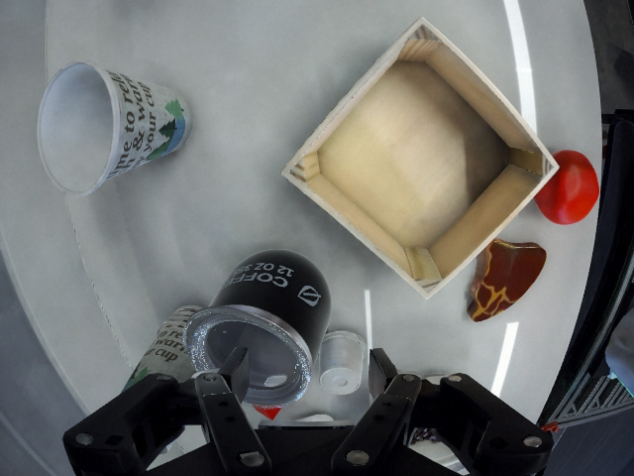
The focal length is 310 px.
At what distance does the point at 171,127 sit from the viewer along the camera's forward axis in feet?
0.695

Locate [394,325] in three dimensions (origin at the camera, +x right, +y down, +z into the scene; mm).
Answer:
(76, 85, 288)

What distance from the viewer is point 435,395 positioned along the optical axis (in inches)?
4.10

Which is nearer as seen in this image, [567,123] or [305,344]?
[305,344]

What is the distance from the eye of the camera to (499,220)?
0.183 m

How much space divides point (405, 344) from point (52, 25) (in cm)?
57.2

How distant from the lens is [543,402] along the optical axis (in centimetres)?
30.3

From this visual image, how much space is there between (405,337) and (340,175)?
172 millimetres

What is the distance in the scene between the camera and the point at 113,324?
1.162 feet

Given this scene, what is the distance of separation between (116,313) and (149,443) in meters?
0.335

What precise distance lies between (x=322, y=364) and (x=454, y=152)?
0.705ft

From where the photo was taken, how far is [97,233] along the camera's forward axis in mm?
306

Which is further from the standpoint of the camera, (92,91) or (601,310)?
(601,310)

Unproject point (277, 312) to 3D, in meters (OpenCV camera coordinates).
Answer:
(-0.023, 0.043, 0.174)

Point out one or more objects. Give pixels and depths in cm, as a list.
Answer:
- small white pod cup (340,350): 27.1 cm
- black tumbler (291,295): 19.4 cm
- wooden box (442,147): 22.3 cm

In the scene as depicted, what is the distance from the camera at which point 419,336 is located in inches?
11.38

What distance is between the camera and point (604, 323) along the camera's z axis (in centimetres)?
31.1

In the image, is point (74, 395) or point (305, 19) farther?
point (74, 395)
